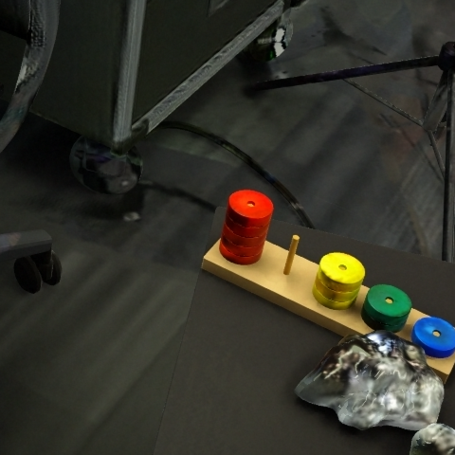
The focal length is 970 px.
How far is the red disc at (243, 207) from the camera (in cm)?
77.6
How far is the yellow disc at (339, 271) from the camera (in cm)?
75.4
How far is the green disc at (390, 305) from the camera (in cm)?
74.3
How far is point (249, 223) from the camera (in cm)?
76.2
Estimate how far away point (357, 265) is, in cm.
76.6
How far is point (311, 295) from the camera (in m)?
0.777
